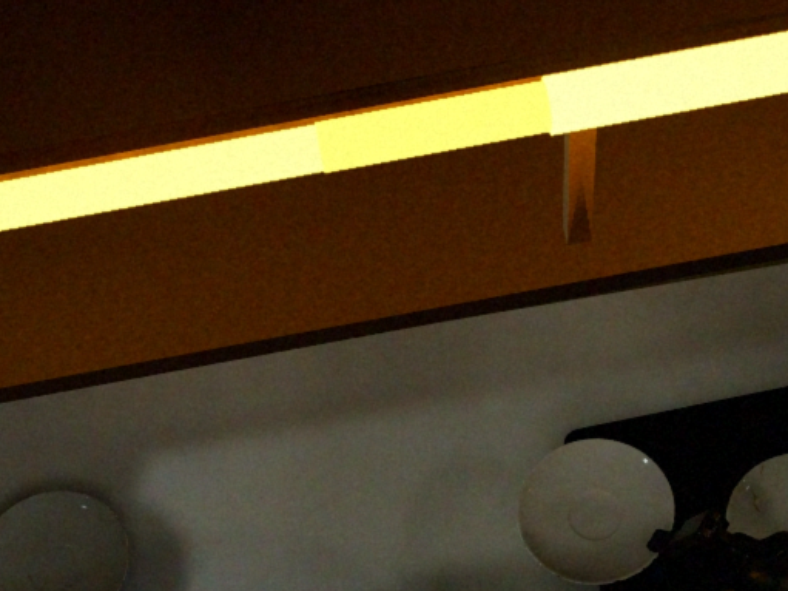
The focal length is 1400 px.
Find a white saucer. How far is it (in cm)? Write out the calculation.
Position in the image: (589, 539)
Opposite edges: (516, 511), (675, 511)
Size in the image = 675 - 516 = 159 px
Actual size ≈ 14.7 cm
Depth = focal length * actual size / size in the image = 1400 * 14.7 / 159 = 129.4 cm
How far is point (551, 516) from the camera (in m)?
1.323
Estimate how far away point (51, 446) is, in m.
1.461
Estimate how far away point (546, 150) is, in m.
0.905
